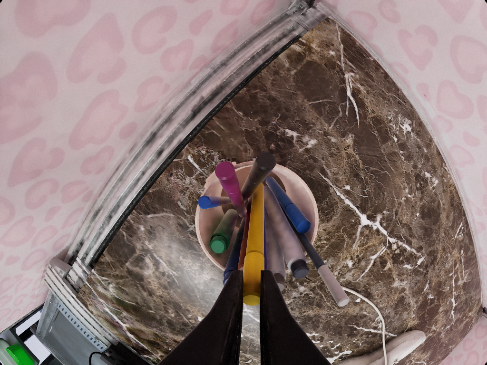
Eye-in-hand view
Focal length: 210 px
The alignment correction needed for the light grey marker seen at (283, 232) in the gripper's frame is 0.024 meters to the right and 0.022 meters down.
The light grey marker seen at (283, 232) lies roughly 0.074 meters from the fingertips.
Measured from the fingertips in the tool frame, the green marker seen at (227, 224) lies 0.024 meters to the left, 0.033 meters down and 0.089 meters forward.
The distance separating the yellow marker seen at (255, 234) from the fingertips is 0.042 meters.
